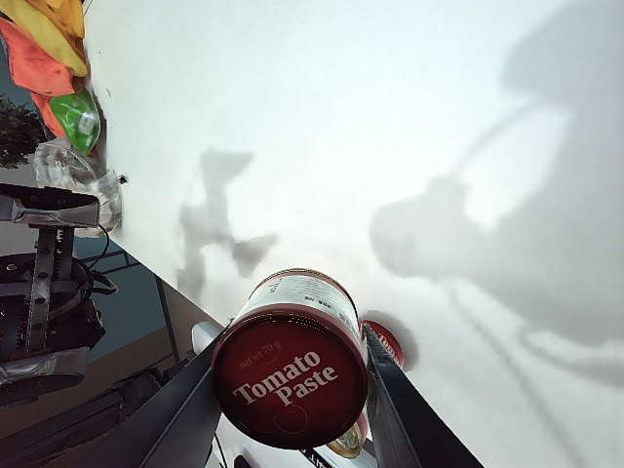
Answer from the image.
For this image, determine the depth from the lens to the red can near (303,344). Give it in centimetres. 7.3 centimetres from the camera.
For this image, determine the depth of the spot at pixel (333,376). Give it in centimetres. 7.4 centimetres from the camera.
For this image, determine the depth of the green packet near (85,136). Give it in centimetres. 54.5 centimetres from the camera.
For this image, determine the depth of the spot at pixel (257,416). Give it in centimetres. 7.9 centimetres from the camera.
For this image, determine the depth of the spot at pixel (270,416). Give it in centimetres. 7.9 centimetres from the camera.
